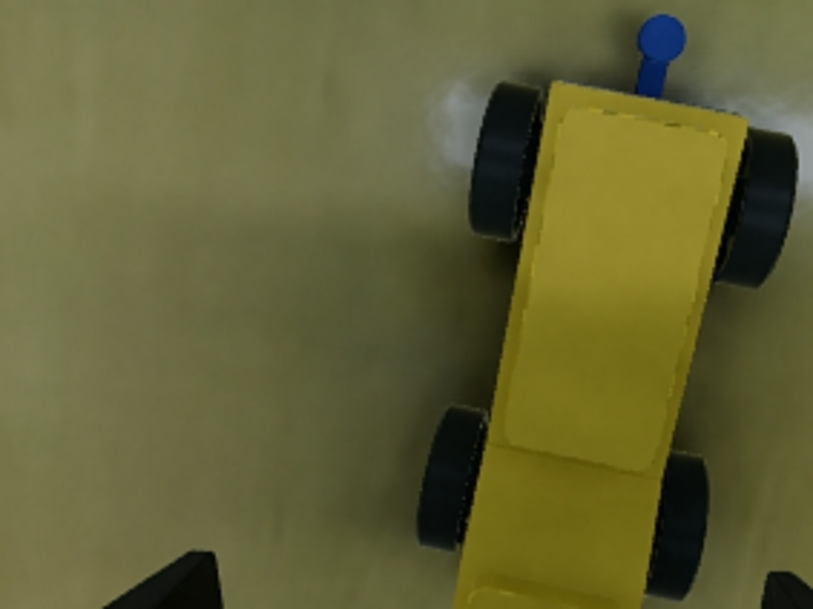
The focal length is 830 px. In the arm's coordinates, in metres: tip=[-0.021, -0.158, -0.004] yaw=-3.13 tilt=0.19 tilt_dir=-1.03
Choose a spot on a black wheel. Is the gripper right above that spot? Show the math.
Black wheel: pixel (504, 127)
Where the gripper would land: (525, 448)
Gap right in the picture ≈ -0.006 m
Gap up in the picture ≈ 0.054 m
Picture right, in the arm's axes = (cos(yaw), sin(yaw)) = (cos(-3.13), sin(-3.13)) = (-1.000, -0.012)
Picture up, in the arm's axes = (-sin(yaw), cos(yaw)) = (0.012, -1.000)
Move = gap right · picture right + gap up · picture up = -0.006 · (-1.000, -0.012) + 0.054 · (0.012, -1.000) = (0.007, -0.054) m
Goal = tip + move = (-0.021, -0.158) + (0.007, -0.054) = (-0.014, -0.212) m
Length of the move = √(0.007² + (-0.054)²) = 0.054 m
Lined up (within 0.02 m)? 0.054 ≥ 0.02, so no
